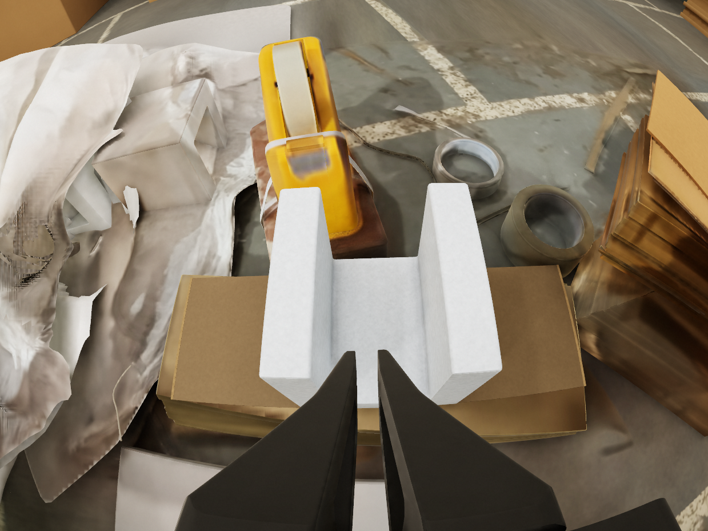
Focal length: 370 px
Work out how far the narrow tan strip at 620,99 is from the camera's viewpoint.
=> 0.544 metres
Work out how far the brownish tape roll at 519,241 is from the camera's viewpoint.
=> 0.354 metres
Work out how far the orange-brown creased cardboard at 697,139 is from the camera's viewpoint.
=> 0.178 metres
Work out how far the surface at 183,442 is from the camera's viewpoint.
=> 0.309 metres
Work out how far the surface at 492,44 is from the camera's viewpoint.
=> 0.639 metres
